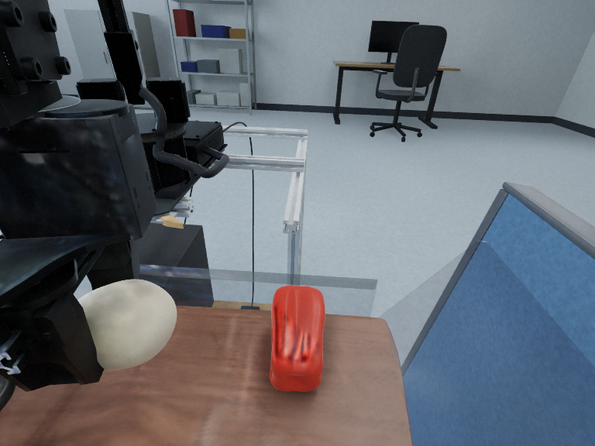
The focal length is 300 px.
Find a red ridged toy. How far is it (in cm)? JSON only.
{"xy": [300, 369], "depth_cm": 17.8}
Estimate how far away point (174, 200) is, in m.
0.363
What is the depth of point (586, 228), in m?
0.232
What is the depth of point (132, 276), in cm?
17.0
